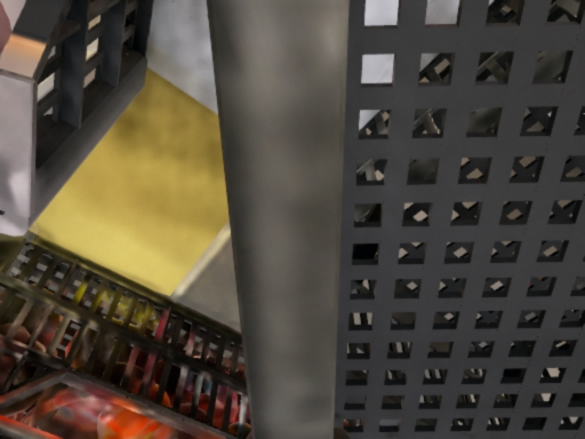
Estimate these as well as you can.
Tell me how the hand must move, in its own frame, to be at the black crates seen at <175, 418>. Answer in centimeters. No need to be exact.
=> 8 centimeters to the left, then 16 centimeters down, then 21 centimeters forward
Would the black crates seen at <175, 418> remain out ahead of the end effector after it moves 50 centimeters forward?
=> No
